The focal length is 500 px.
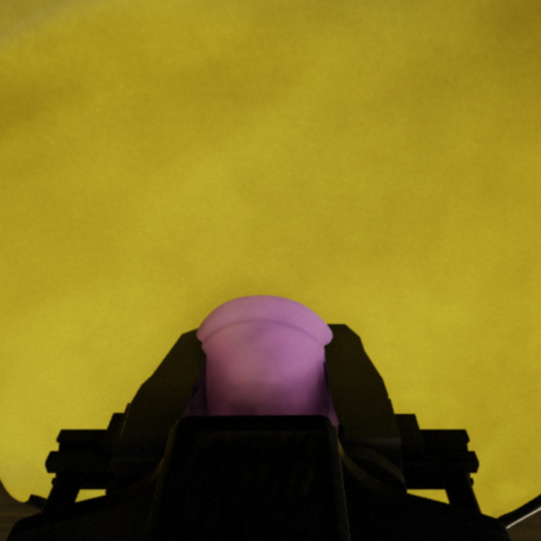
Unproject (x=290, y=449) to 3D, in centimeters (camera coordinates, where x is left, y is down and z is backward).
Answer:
(-0.3, 2.9, -7.9)

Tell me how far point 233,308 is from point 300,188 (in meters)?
0.049

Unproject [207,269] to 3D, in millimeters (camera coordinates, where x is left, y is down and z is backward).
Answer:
(23, 0, -179)

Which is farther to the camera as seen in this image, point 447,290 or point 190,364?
point 447,290

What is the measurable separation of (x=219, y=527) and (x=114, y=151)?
123 mm

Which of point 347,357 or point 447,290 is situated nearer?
point 347,357

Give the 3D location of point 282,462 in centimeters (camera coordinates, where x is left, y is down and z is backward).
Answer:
(-0.2, 3.0, -7.7)

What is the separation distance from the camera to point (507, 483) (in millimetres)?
222

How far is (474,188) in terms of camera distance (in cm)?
16.1

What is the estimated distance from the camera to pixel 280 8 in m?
0.134

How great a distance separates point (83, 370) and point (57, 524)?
113 millimetres

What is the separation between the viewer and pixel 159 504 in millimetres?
71

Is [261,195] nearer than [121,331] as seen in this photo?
Yes

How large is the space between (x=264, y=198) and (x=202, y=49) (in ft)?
0.158

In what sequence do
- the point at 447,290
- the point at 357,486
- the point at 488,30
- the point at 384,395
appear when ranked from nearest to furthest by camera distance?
the point at 357,486 < the point at 384,395 < the point at 488,30 < the point at 447,290

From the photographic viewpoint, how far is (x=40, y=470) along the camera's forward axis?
227 millimetres

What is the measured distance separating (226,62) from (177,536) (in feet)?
0.397

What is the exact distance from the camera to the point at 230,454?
0.257ft

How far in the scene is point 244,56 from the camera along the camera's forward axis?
0.141 m

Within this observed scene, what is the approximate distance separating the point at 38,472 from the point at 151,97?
17.7 centimetres

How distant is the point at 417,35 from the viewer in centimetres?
13.8

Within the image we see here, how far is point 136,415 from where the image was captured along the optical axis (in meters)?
0.115

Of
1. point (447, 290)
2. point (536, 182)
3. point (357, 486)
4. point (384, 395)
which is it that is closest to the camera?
point (357, 486)
